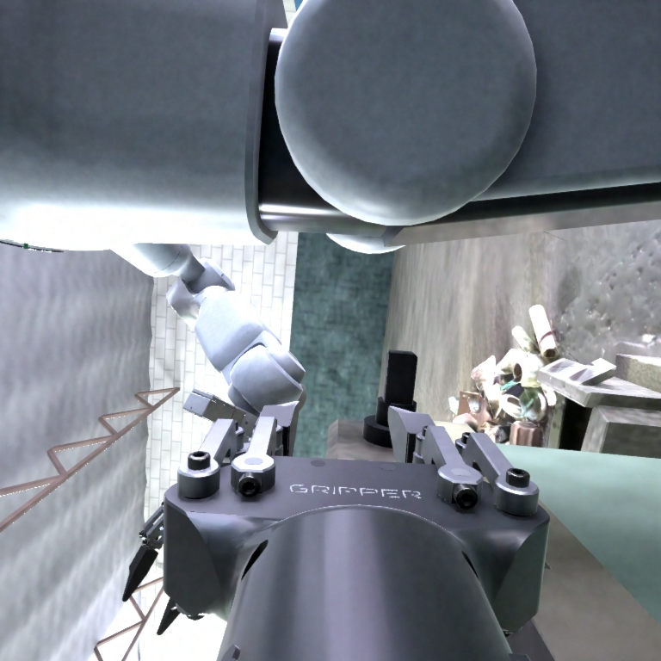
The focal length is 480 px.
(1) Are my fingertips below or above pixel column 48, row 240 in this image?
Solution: Below.
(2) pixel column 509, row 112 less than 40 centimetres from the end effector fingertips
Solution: Yes.
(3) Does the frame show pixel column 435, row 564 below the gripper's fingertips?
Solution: Yes.
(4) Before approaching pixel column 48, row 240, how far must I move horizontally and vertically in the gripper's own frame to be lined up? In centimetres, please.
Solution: Left: 21.4 centimetres / up: 8.5 centimetres.
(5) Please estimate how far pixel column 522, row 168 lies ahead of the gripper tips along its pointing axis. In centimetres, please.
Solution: 6.7 centimetres.
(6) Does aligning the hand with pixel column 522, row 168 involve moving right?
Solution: Yes.
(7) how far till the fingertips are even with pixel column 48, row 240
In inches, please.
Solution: 5.3 inches.
